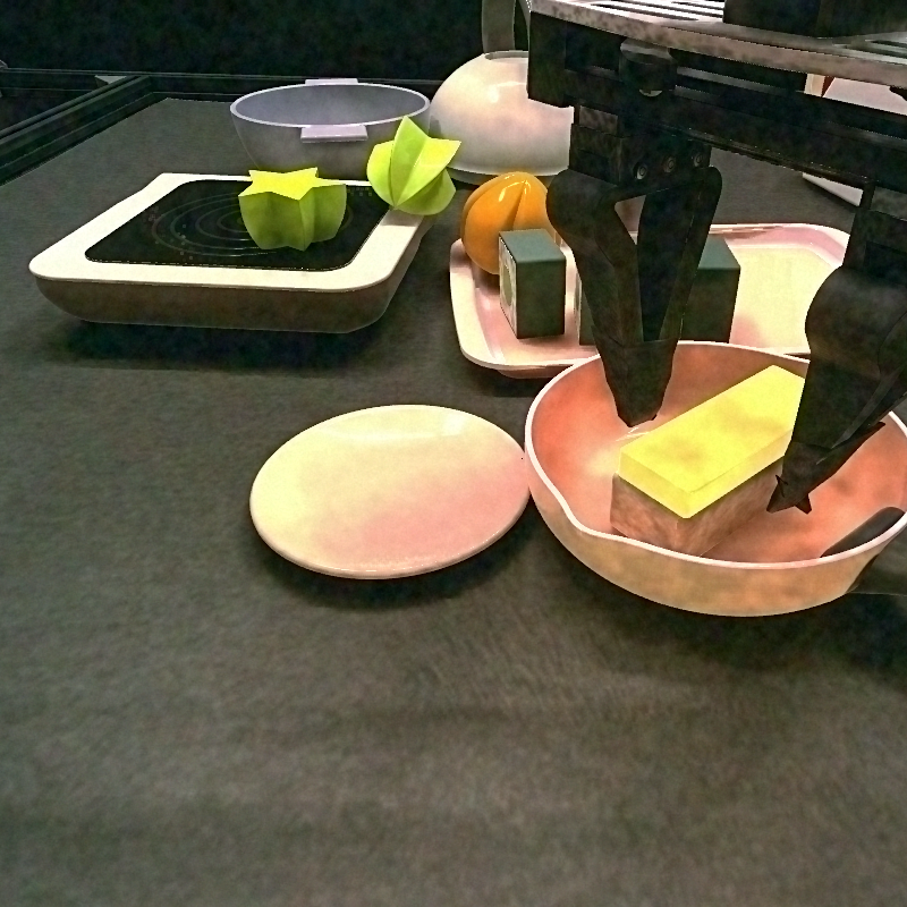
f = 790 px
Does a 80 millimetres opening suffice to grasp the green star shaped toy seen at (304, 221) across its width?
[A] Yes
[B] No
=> [A]
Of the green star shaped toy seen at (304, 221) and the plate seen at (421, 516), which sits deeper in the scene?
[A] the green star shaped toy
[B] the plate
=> [A]
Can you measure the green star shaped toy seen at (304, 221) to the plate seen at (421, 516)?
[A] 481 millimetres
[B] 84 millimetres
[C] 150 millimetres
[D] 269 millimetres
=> [C]
